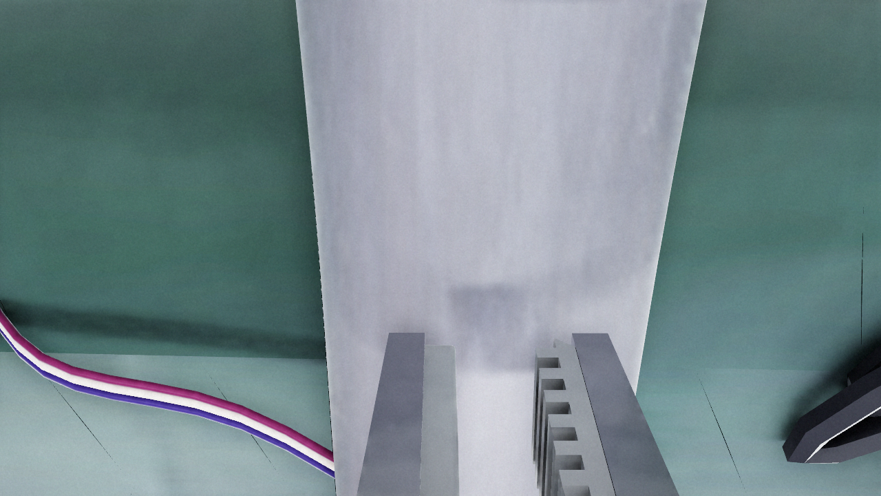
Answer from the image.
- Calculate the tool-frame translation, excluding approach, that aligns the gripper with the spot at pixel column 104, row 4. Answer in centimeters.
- Shift 5.4 cm to the left and 3.0 cm up.
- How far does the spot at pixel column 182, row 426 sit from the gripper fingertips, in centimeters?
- 9.5 cm from the fingertips.
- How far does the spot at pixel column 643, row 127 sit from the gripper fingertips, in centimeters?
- 3.0 cm from the fingertips.
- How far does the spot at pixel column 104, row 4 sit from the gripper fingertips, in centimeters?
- 8.3 cm from the fingertips.
